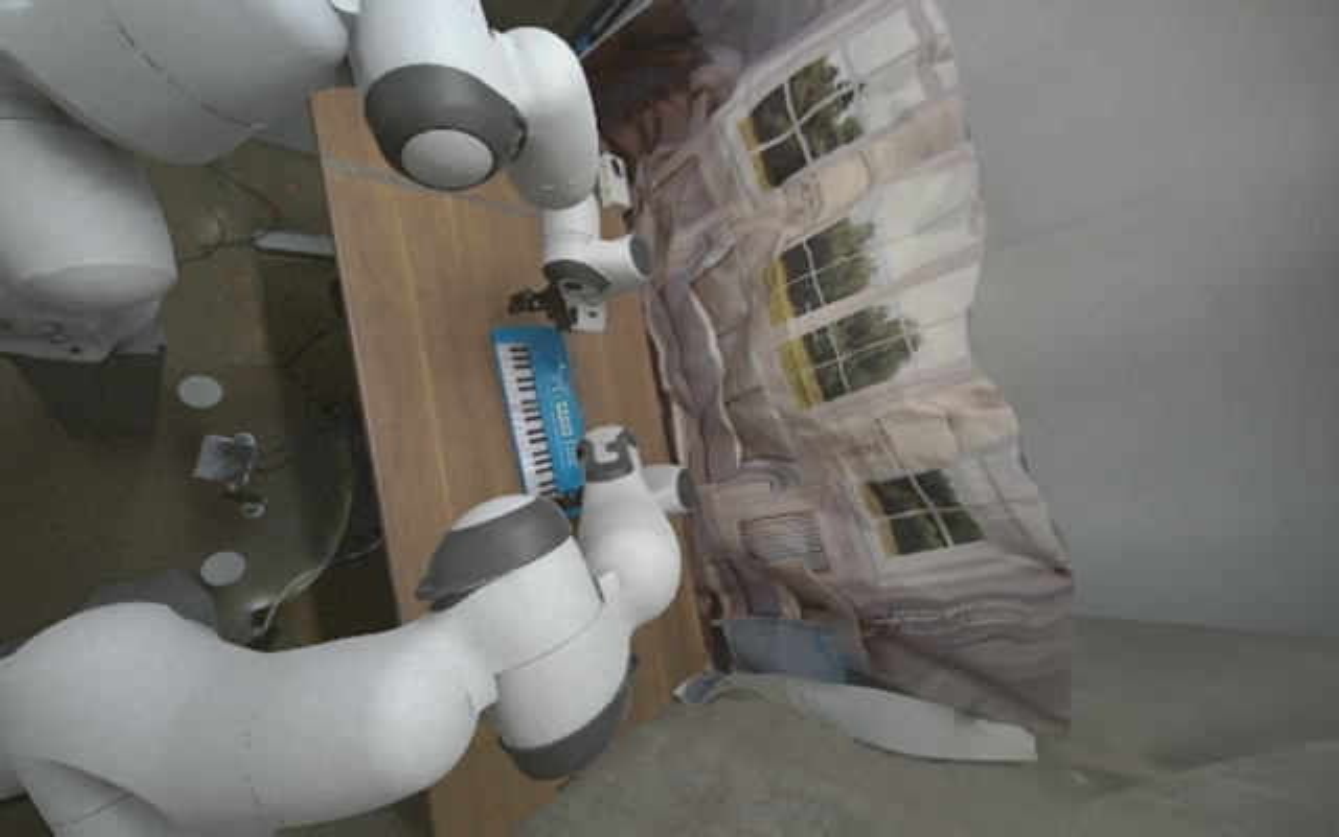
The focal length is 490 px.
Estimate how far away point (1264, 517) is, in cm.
120.5
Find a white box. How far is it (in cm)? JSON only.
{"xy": [607, 189], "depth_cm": 133.0}
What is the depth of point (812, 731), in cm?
106.8
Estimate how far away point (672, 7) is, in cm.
116.3
